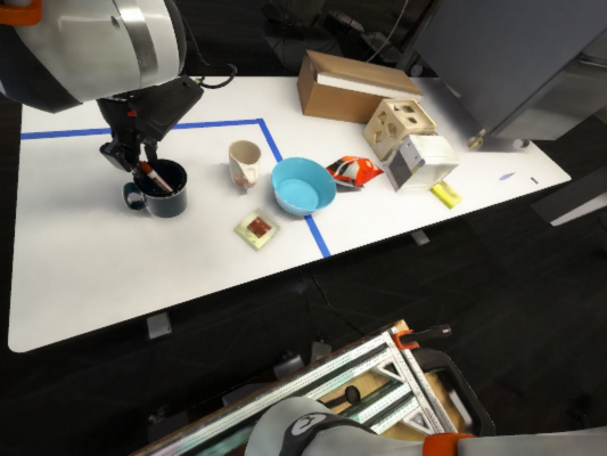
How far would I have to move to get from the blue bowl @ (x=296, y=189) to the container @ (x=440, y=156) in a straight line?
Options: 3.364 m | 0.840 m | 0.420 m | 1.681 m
0.420 m
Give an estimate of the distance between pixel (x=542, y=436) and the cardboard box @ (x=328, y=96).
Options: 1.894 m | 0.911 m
0.911 m
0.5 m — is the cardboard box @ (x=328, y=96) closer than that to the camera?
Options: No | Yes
No
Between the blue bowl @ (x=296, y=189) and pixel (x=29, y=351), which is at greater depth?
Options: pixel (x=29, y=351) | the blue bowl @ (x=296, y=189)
the blue bowl @ (x=296, y=189)
